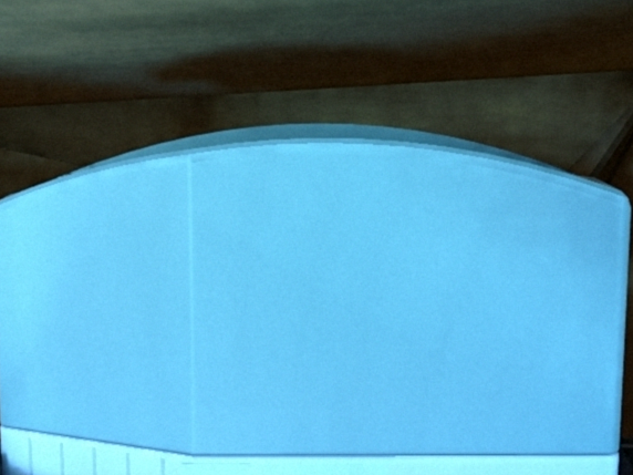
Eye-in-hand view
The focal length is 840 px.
What's the z-distance of the spot at pixel (133, 303) from the camera?
1: 255 mm 2: 81 mm 3: 144 mm
Answer: 2
Find the distance between the spot at pixel (143, 172) and the camera.
1: 79 mm 2: 149 mm
Answer: 1
Please compute the straight-line distance between the spot at pixel (429, 292) and the spot at pixel (143, 172).
1: 14 mm 2: 30 mm 3: 7 mm
Answer: 2
Tell me the distance from the viewpoint to the spot at pixel (429, 292).
1: 79 mm 2: 147 mm
Answer: 1
Depth to the spot at pixel (199, 195), please.
1: 28 mm 2: 78 mm 3: 17 mm 4: 47 mm
Answer: 2
What's the depth of the spot at pixel (519, 391) in this frame?
1: 81 mm 2: 159 mm 3: 223 mm 4: 113 mm
Answer: 1
